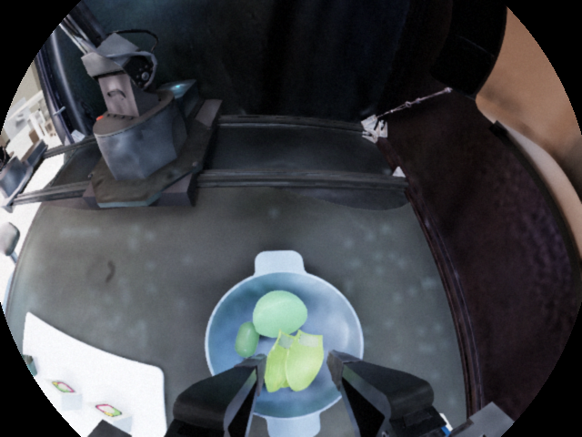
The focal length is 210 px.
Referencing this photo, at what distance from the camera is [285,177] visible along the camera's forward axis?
10.90 inches

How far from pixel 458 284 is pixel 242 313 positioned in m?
0.276

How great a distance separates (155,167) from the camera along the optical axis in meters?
0.224

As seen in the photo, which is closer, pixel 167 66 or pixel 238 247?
pixel 238 247

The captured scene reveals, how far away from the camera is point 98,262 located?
18.4 cm

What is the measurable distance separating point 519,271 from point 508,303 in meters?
0.040

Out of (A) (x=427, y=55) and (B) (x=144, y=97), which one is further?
(A) (x=427, y=55)

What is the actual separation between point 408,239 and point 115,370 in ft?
1.314

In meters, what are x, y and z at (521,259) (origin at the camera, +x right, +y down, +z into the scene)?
(0.254, 0.045, 0.124)

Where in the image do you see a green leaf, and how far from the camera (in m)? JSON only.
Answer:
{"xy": [299, 355], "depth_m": 0.158}

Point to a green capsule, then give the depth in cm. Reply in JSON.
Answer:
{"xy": [243, 344], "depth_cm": 15.2}

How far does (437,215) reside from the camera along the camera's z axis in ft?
0.903

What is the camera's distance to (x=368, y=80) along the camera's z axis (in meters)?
0.330

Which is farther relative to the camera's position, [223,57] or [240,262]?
[223,57]

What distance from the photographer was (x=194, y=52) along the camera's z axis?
10.87 inches

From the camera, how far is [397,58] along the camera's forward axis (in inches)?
10.62

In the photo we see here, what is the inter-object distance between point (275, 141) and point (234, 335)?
0.313 m

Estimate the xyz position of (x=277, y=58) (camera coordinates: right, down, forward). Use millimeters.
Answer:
(-23, -277, 288)

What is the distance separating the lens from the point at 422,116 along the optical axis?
280mm
